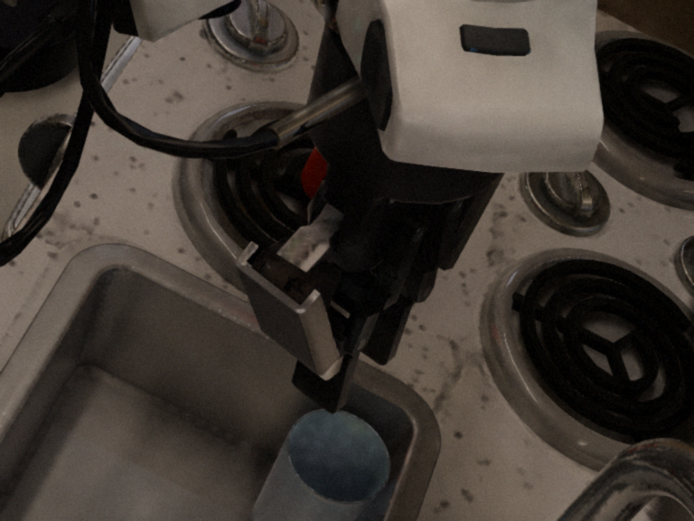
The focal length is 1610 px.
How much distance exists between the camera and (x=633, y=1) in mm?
983

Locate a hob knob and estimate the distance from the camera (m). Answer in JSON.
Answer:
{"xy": [566, 198], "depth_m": 0.851}

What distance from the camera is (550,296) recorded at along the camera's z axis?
2.646ft

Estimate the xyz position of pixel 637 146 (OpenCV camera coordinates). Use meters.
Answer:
(0.165, -0.065, 0.911)

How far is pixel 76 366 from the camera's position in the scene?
29.79 inches

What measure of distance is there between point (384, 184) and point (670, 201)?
400 millimetres

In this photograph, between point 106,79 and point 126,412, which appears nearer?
point 126,412

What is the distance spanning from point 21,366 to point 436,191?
0.22m

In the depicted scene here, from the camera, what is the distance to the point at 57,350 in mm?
685

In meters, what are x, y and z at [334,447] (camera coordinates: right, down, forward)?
(-0.006, 0.085, 0.736)

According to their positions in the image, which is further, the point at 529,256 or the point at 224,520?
the point at 529,256

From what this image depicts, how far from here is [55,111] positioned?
155.4 centimetres

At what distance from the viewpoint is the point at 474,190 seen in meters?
0.54

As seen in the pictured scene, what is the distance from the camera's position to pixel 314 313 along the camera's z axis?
545 millimetres

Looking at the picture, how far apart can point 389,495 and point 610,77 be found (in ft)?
1.09

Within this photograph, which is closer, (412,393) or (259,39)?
(412,393)

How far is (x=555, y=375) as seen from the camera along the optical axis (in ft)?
2.48

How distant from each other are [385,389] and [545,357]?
8.2 cm
